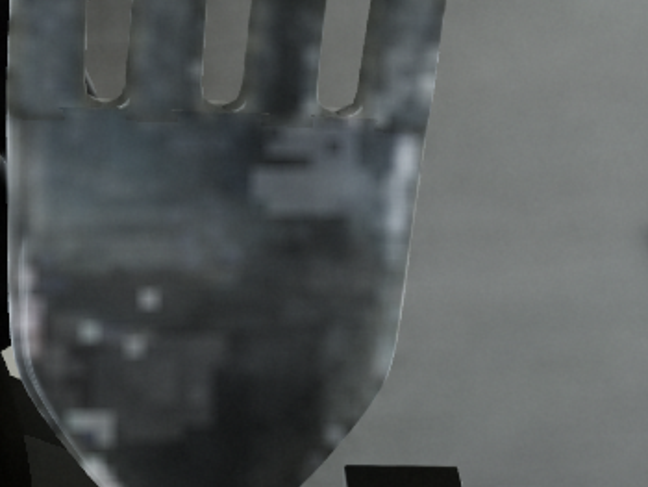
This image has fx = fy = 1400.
- closest to cam between point (582, 39) and point (395, 474)?
= point (395, 474)
- Of point (199, 95) and point (460, 423), which one is farther from the camera?
= point (460, 423)
- How far are point (582, 39) and the metal fork at (271, 276) from each other, in m? Number only.
= 0.301
- What depth would a depth sensor at the camera report for the metal fork at (271, 276), in m? Number only.
= 0.091
- What is the distance between the camera and point (86, 287), in m? Number only.
= 0.090
